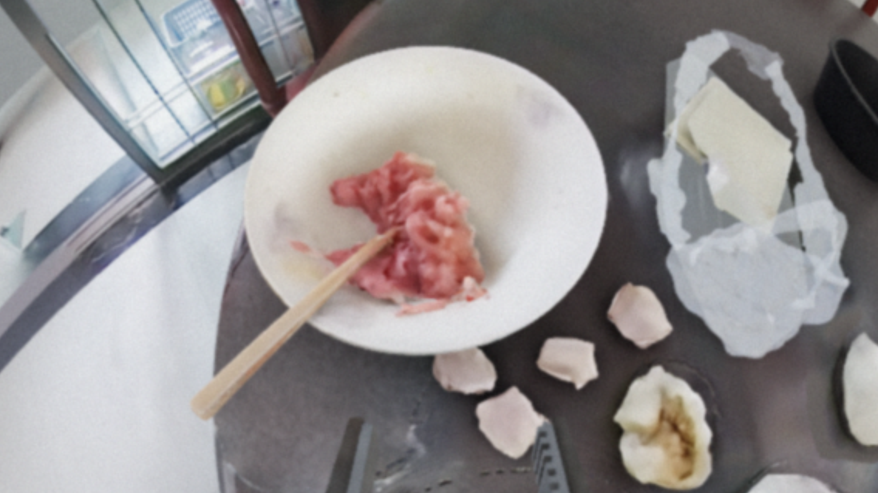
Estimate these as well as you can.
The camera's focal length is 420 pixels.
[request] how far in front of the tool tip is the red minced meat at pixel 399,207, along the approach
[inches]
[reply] 5.5 in
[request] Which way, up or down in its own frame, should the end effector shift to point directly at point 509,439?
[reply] Down
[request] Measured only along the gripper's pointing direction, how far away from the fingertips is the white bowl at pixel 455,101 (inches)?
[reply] 7.3 in
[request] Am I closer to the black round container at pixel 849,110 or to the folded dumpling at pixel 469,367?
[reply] The folded dumpling
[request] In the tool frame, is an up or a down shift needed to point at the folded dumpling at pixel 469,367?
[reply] Down
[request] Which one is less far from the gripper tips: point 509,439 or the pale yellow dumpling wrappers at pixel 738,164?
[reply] Point 509,439
